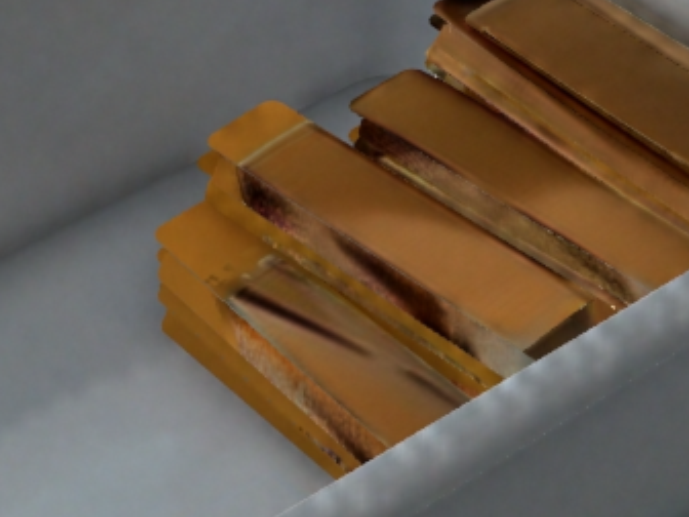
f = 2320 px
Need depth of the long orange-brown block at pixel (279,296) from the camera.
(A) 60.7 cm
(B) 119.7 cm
(A) 60.7 cm
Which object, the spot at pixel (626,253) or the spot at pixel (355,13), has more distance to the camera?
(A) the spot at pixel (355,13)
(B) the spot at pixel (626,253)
(A) the spot at pixel (355,13)
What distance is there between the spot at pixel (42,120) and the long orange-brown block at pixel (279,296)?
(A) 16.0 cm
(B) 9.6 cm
(B) 9.6 cm
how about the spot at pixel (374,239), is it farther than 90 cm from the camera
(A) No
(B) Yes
(A) No
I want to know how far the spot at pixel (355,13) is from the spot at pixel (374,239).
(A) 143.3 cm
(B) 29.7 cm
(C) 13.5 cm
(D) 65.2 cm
(C) 13.5 cm
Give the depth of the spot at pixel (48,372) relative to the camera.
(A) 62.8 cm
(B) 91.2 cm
(A) 62.8 cm
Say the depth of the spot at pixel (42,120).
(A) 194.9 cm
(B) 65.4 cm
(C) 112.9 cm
(B) 65.4 cm
